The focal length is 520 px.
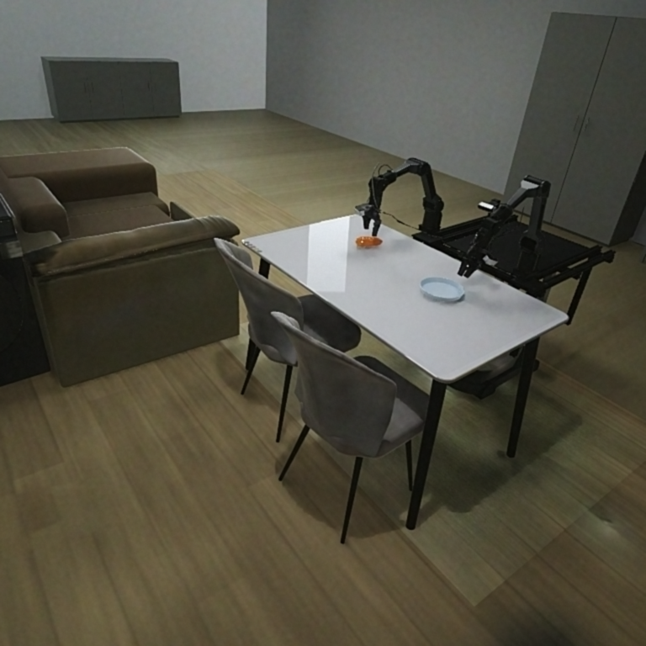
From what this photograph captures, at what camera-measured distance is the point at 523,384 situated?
216.7 cm

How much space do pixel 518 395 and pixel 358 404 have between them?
0.932m

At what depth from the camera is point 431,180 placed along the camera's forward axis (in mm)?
2509

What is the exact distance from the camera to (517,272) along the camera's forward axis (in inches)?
91.50

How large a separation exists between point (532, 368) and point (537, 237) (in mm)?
560

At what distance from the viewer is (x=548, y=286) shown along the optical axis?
2357 millimetres

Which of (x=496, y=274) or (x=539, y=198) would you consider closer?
(x=539, y=198)

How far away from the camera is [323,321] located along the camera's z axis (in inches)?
91.50

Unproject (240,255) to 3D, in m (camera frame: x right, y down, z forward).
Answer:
(-0.347, -0.284, 2.172)

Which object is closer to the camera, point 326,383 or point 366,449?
point 326,383

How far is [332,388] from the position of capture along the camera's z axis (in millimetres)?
1600

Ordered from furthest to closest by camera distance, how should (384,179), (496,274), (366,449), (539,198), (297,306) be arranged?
(496,274) > (384,179) > (539,198) > (297,306) > (366,449)

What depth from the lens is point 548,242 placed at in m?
2.832

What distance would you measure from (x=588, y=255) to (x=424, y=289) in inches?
46.12

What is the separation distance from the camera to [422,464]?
6.135ft

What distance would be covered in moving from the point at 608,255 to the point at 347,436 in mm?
1843

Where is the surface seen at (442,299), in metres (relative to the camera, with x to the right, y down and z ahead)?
(0.465, -0.094, 2.023)
